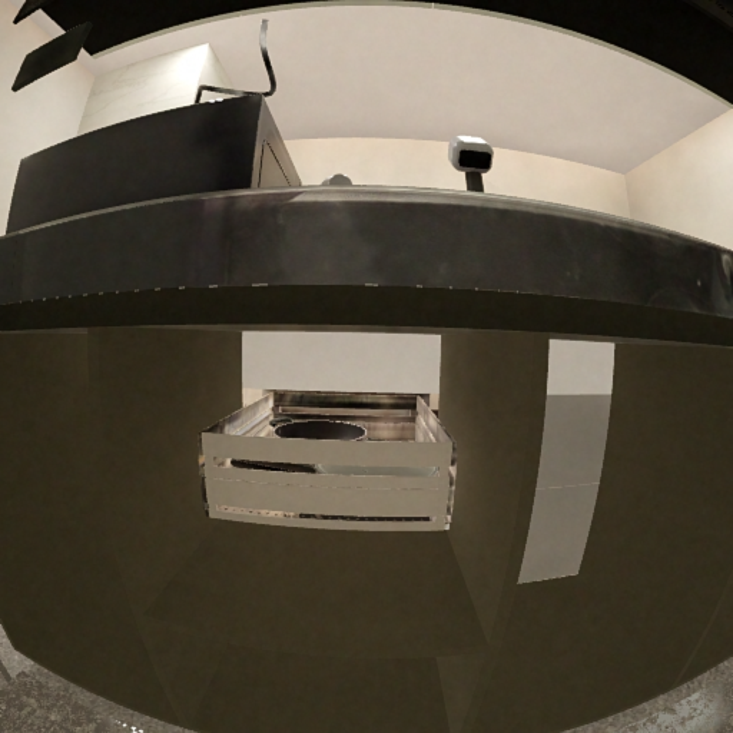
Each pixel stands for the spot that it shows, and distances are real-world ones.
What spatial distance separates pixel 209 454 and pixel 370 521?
0.908 ft

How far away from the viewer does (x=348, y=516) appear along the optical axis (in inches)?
23.06

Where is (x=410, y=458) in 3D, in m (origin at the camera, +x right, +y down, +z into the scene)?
(0.065, 0.138, 0.553)

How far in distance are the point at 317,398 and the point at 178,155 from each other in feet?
2.431

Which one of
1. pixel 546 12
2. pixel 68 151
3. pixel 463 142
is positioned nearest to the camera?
pixel 68 151

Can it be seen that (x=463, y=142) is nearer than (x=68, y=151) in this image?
No

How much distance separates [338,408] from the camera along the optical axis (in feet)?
3.403

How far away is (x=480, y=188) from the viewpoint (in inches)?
46.38

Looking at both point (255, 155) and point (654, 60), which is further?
point (654, 60)

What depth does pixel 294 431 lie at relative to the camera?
959 millimetres

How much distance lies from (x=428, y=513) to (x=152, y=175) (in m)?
0.613

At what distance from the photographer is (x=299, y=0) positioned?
57.5cm

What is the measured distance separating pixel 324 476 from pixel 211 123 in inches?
20.10

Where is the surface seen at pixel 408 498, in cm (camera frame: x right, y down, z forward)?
(6.5, 20.4, 55.8)

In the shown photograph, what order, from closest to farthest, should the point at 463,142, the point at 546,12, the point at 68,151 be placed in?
1. the point at 68,151
2. the point at 546,12
3. the point at 463,142

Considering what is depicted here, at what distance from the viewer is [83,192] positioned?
14.38 inches

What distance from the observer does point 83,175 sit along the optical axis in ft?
1.192

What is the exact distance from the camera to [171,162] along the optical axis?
1.192ft

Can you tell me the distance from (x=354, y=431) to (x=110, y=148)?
810mm

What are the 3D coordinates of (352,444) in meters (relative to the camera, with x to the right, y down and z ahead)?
(-0.020, 0.116, 0.552)

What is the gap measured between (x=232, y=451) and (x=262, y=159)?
0.422 m

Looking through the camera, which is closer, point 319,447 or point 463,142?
point 319,447

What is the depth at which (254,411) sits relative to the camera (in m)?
0.843
